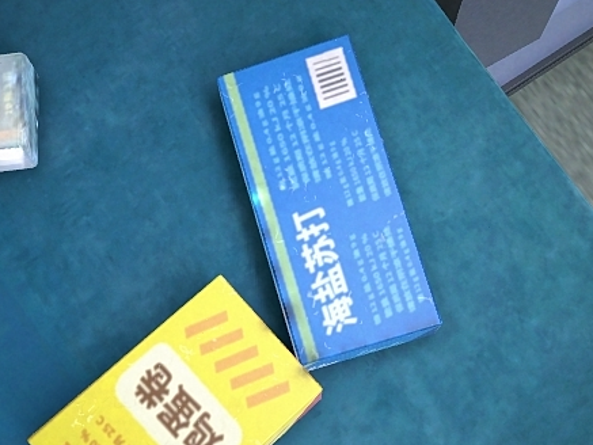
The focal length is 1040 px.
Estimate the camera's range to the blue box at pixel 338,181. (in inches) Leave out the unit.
28.7

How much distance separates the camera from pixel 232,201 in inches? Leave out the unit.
30.3

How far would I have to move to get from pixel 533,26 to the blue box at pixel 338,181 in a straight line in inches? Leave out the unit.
18.7

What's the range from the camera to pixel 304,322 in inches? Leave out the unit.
27.7

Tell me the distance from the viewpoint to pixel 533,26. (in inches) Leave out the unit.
43.7

